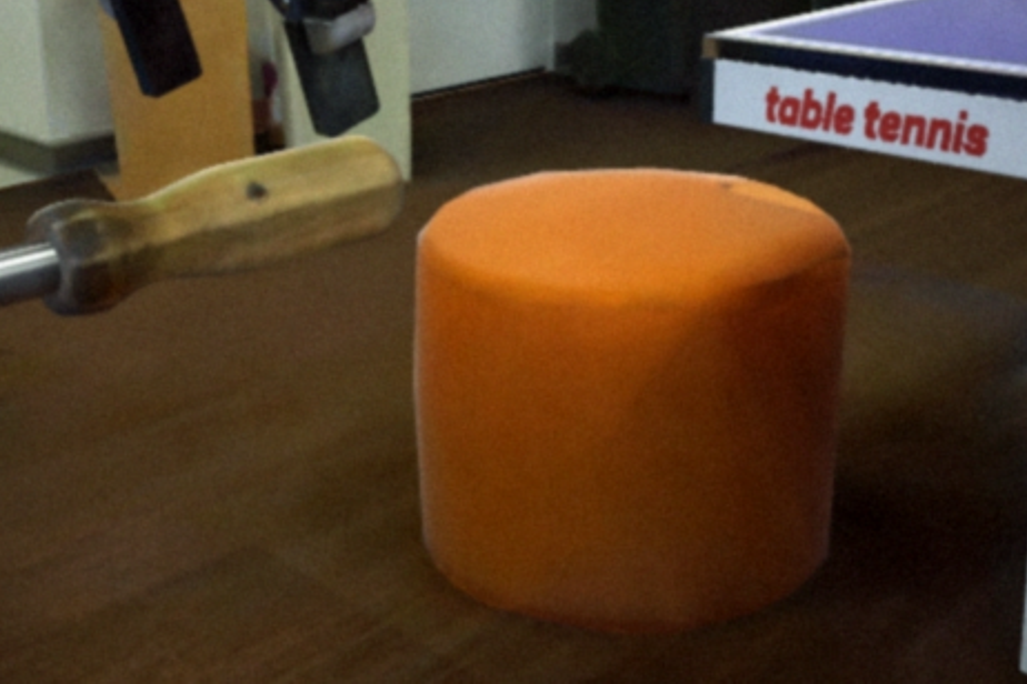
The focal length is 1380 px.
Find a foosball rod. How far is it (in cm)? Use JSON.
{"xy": [305, 187], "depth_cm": 43.5}
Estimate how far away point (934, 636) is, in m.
1.616
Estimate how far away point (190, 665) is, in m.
1.586
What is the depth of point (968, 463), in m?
2.030
